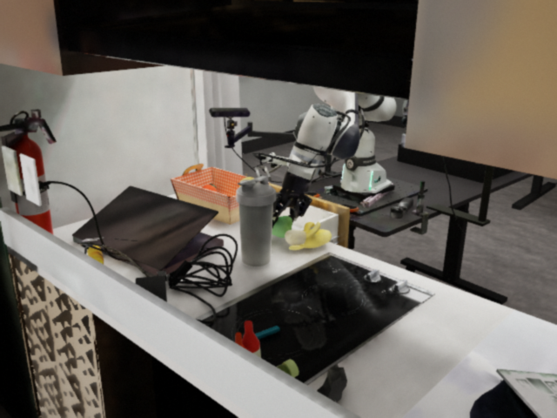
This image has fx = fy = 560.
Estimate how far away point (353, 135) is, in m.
1.51
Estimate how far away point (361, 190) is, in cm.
221.4
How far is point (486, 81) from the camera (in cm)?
51.3
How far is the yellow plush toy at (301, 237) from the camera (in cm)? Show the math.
Actual size ≈ 10.5 cm
Opposite edges: (289, 243), (325, 229)
Apparent size = sqrt((325 - 289)^2 + (243 - 229)^2) = 39 px
Distance from the camera = focal length * actual size / apparent size = 560 * 10.5 / 39 = 150.8 cm
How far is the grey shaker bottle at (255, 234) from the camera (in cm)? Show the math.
Actual size ≈ 7.8 cm
Opposite edges: (240, 234), (271, 234)
Apparent size = 271 - 240 = 31 px
Distance from the camera = focal length * actual size / apparent size = 560 * 7.8 / 31 = 140.9 cm
